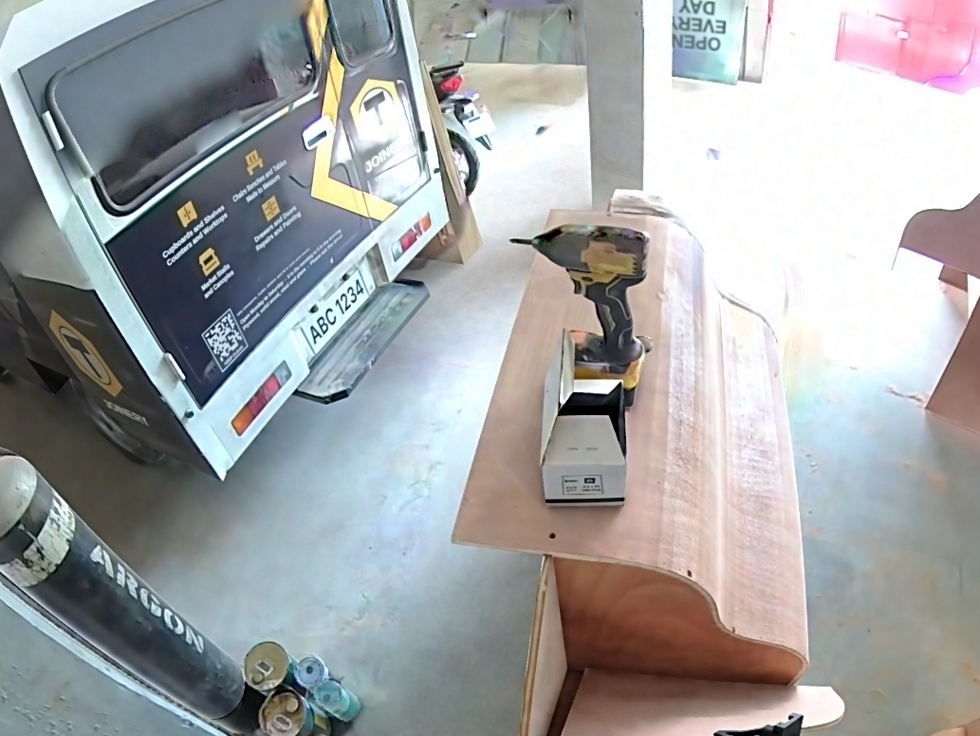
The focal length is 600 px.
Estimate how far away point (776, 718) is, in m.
0.74
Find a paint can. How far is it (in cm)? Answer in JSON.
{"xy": [271, 718], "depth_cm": 152.5}
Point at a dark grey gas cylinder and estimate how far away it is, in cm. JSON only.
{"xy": [112, 621], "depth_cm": 109.2}
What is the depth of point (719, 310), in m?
1.19
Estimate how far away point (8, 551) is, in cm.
82.8
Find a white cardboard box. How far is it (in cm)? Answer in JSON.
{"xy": [595, 455], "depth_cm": 63.8}
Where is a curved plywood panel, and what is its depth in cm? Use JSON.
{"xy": [654, 719], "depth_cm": 73.1}
